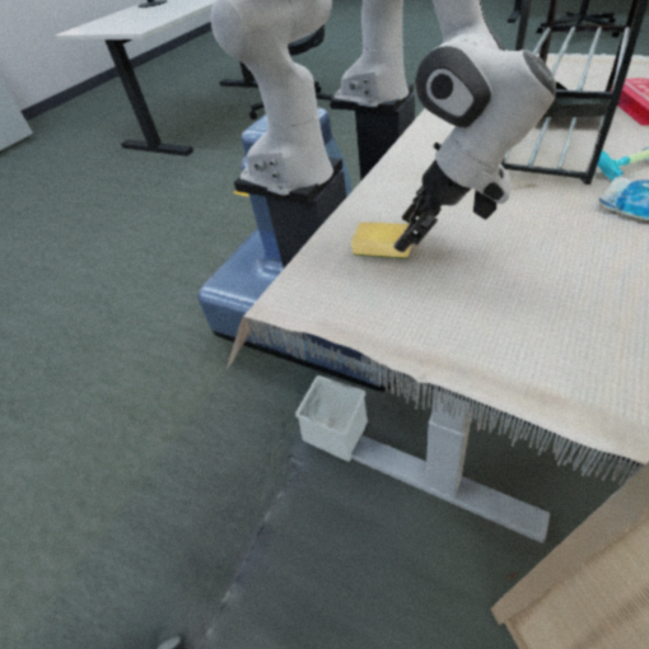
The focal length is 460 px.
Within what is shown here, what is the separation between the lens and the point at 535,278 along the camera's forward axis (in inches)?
29.30

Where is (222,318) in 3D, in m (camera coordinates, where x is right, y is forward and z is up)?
(-0.345, 1.552, 0.027)

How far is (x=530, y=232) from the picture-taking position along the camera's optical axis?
82.6cm

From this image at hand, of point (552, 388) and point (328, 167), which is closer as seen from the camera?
point (552, 388)

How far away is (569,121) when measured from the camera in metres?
1.101

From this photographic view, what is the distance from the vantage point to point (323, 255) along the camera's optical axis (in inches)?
33.83

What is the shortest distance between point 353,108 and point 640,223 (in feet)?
2.780

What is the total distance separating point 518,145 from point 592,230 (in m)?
0.355

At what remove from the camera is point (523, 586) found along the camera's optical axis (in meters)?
0.855

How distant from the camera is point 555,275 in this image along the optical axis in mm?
742

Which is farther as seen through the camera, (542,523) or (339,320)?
(542,523)

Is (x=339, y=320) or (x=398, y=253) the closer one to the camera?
(x=339, y=320)

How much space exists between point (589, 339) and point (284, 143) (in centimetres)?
68.4

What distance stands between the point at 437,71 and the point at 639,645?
0.784 m

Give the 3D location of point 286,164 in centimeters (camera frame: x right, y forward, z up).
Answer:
(-7.9, 96.1, 34.8)

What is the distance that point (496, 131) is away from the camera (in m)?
0.603

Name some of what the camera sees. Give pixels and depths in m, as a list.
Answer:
- yellow sponge [372, 239]: 0.819 m
- whitish storage box [331, 400]: 1.442 m

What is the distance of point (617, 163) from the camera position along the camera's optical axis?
89.4cm
